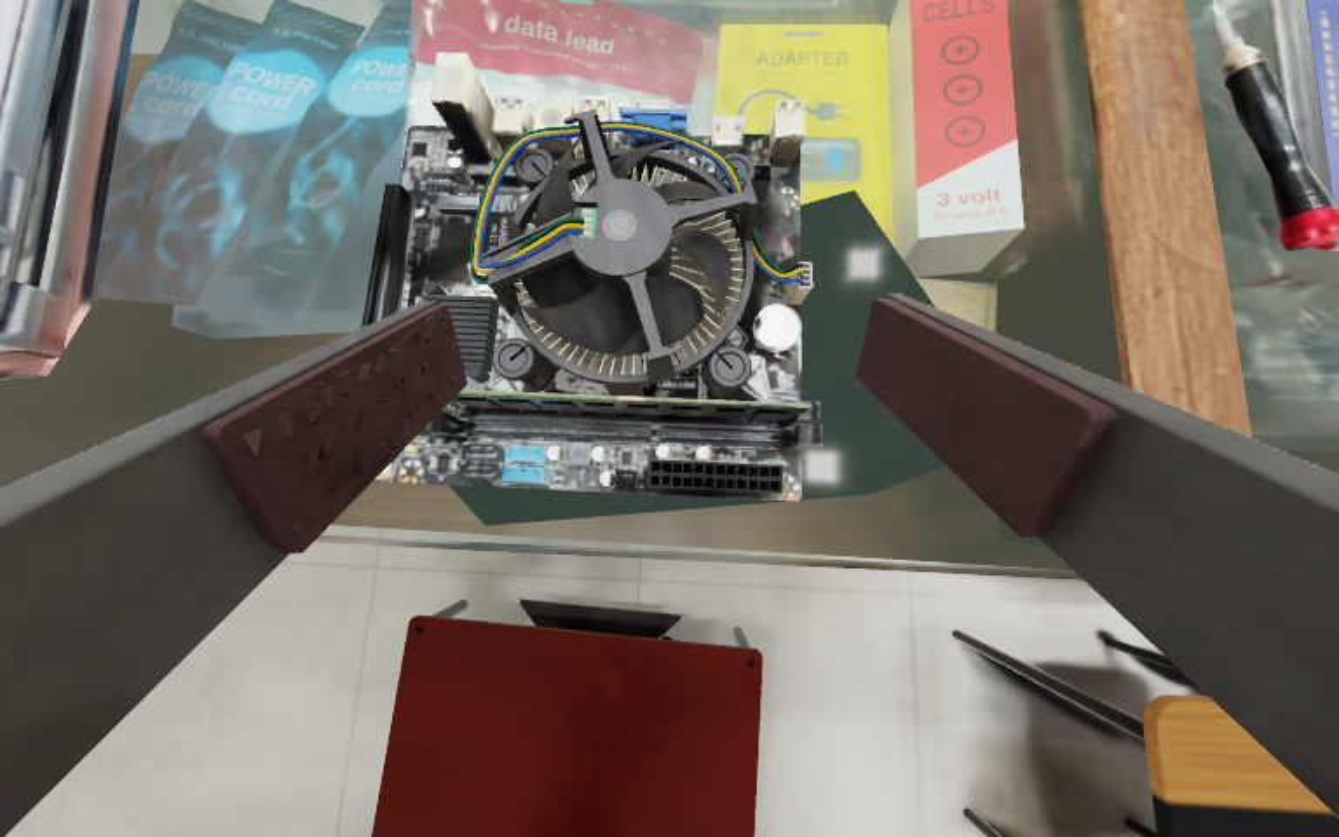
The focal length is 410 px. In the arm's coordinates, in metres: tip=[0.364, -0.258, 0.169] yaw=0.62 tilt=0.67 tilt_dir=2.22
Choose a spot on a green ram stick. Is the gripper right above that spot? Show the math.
Green ram stick: pixel (621, 407)
Where the gripper would land: (669, 404)
Gap right in the picture ≈ -0.018 m
Gap up in the picture ≈ -0.004 m
Picture right, in the arm's axes = (cos(yaw), sin(yaw)) = (cos(0.62), sin(0.62)) = (0.814, 0.581)
Picture up, in the arm's axes = (-sin(yaw), cos(yaw)) = (-0.581, 0.814)
Move = gap right × picture right + gap up × picture up = -0.018 × (0.814, 0.581) + (-0.004) × (-0.581, 0.814) = (-0.012, -0.014) m
New position = tip + move = (0.364, -0.258) + (-0.012, -0.014) = (0.352, -0.272) m
Length of the move = √((-0.012)² + (-0.014)²) = 0.018 m
Lined up (within 0.02 m)? 0.018 < 0.02, so yes
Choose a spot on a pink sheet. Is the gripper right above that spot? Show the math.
Pink sheet: pixel (96, 225)
Where the gripper would land: (669, 404)
Gap right in the picture ≈ -0.266 m
Gap up in the picture ≈ 0.093 m
Picture right, in the arm's axes = (cos(yaw), sin(yaw)) = (cos(0.62), sin(0.62)) = (0.814, 0.581)
Picture up, in the arm's axes = (-sin(yaw), cos(yaw)) = (-0.581, 0.814)
Move = gap right × picture right + gap up × picture up = -0.266 × (0.814, 0.581) + 0.093 × (-0.581, 0.814) = (-0.271, -0.079) m
New position = tip + move = (0.364, -0.258) + (-0.271, -0.079) = (0.093, -0.337) m
Length of the move = √((-0.271)² + (-0.079)²) = 0.282 m
Lined up (within 0.02 m)? 0.282 ≥ 0.02, so no
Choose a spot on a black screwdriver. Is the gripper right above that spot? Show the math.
Black screwdriver: pixel (1308, 215)
Where the gripper would land: (669, 404)
Gap right in the picture ≈ 0.268 m
Gap up in the picture ≈ 0.071 m
Picture right, in the arm's axes = (cos(yaw), sin(yaw)) = (cos(0.62), sin(0.62)) = (0.814, 0.581)
Picture up, in the arm's axes = (-sin(yaw), cos(yaw)) = (-0.581, 0.814)
Move = gap right × picture right + gap up × picture up = 0.268 × (0.814, 0.581) + 0.071 × (-0.581, 0.814) = (0.177, 0.214) m
New position = tip + move = (0.364, -0.258) + (0.177, 0.214) = (0.541, -0.044) m
Length of the move = √(0.177² + 0.214²) = 0.278 m
Lined up (within 0.02 m)? 0.278 ≥ 0.02, so no
